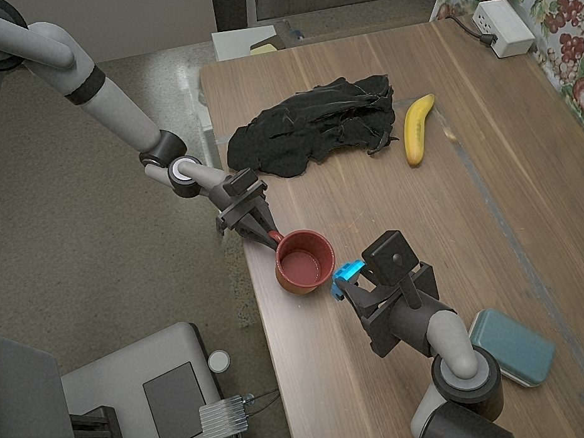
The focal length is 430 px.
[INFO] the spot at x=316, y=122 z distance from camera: 812 mm.
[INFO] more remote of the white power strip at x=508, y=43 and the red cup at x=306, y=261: The white power strip.
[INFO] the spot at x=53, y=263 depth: 1662 mm.
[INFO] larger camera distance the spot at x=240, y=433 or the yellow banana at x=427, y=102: The spot at x=240, y=433.
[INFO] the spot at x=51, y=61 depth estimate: 546 mm.
